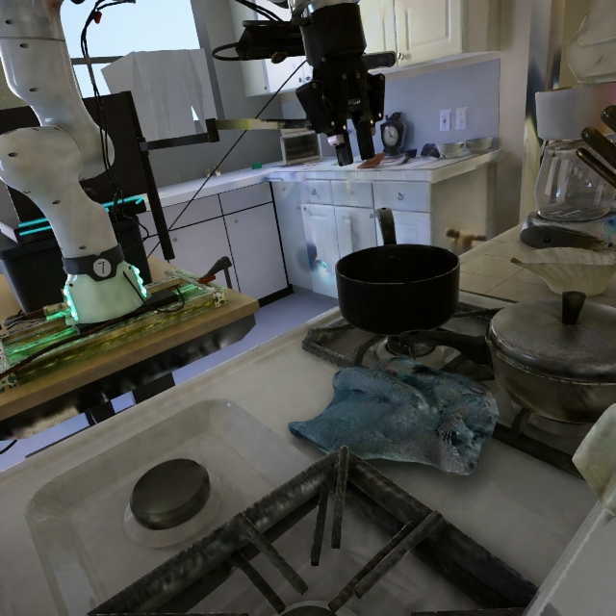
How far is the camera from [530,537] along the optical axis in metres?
0.368

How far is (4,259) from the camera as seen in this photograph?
42.27 inches

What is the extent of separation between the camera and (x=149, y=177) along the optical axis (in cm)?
135.6

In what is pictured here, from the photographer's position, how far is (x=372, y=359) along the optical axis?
70.2cm

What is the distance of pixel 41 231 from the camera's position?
1112 millimetres

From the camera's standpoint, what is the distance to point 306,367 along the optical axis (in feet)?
2.133

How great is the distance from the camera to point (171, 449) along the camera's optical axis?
1.849ft

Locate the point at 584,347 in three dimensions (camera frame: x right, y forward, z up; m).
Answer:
(0.260, 0.424, -0.037)

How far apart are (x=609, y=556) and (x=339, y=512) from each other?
0.254 meters

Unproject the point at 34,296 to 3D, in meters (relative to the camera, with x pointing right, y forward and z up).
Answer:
(-0.689, 1.136, 0.028)

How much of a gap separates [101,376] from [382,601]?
72.2 cm

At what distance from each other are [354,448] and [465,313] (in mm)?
326

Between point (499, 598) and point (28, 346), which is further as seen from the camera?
point (28, 346)

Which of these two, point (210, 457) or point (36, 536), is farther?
point (210, 457)

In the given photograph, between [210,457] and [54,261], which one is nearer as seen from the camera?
[210,457]

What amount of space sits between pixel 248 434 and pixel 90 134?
0.698 metres

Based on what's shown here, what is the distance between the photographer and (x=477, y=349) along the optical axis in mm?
509
